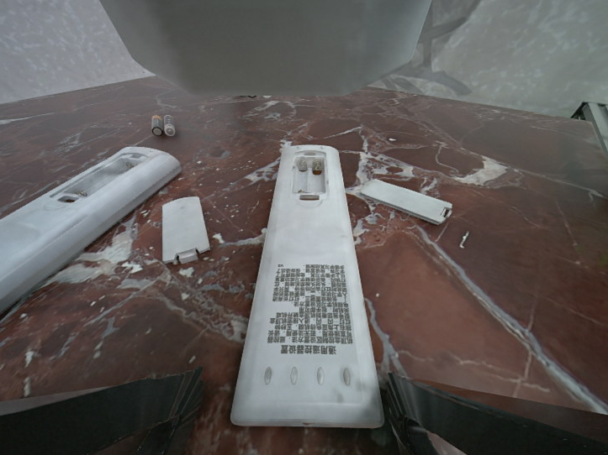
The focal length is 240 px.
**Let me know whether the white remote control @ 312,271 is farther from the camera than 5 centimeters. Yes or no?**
yes

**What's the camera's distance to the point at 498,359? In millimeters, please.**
The camera is 96 millimeters from the point at 498,359.

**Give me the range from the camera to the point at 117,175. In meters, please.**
Depth: 0.187 meters.

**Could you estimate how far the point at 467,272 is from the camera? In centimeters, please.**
About 12.7 centimeters from the camera.

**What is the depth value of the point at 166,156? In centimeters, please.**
Approximately 18.9 centimeters.

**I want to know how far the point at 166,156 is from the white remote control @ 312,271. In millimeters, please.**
Somewhere around 159 millimeters.

